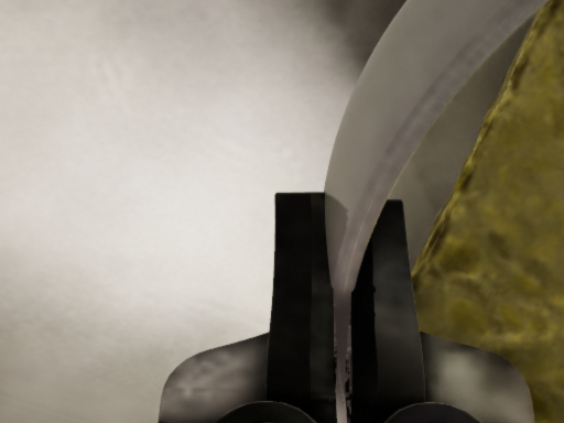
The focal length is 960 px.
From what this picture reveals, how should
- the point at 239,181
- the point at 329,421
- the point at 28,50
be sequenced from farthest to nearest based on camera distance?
the point at 239,181 → the point at 28,50 → the point at 329,421

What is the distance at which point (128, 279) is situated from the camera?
19.7cm

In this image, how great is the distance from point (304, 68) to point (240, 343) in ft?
0.254

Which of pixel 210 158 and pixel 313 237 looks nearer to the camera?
pixel 313 237

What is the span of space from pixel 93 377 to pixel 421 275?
0.098 meters

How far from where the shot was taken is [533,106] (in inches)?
5.34

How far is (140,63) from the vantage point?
6.70 inches

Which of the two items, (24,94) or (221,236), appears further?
(221,236)

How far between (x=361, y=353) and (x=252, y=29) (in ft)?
0.265

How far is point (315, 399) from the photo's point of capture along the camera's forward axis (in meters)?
0.102

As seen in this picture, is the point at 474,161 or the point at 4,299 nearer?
the point at 474,161

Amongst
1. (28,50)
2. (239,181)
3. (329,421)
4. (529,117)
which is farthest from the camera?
(239,181)

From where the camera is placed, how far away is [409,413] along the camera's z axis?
0.317ft

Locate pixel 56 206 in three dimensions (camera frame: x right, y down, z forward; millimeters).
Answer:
(-43, -1, 184)

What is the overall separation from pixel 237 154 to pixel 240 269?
29mm

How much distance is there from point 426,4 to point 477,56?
1.8cm

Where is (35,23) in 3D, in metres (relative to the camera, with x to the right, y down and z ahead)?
(-0.041, -0.031, 0.162)

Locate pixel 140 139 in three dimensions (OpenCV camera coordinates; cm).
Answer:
(-2.6, -1.3, 17.9)

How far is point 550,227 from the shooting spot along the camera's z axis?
0.448 feet

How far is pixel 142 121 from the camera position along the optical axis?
177mm

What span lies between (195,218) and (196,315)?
1.02 inches

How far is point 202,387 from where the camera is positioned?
0.107 metres

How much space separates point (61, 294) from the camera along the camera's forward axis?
19.6 cm
